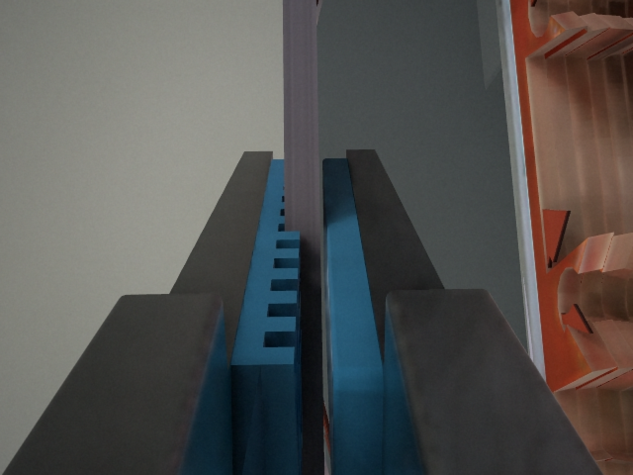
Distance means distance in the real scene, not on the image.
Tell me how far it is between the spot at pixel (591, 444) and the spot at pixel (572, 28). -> Around 24.4 centimetres, point to point.
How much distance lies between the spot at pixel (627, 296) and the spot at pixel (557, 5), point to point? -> It's about 18.5 centimetres.
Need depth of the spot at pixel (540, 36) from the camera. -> The depth is 42.4 centimetres.
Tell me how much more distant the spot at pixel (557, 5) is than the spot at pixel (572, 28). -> I'd say 5.7 centimetres.
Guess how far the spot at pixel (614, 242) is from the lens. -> 36.6 centimetres or so.
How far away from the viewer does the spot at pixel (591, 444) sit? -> Its depth is about 41.9 centimetres.
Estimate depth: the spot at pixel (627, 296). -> About 40.8 centimetres from the camera.
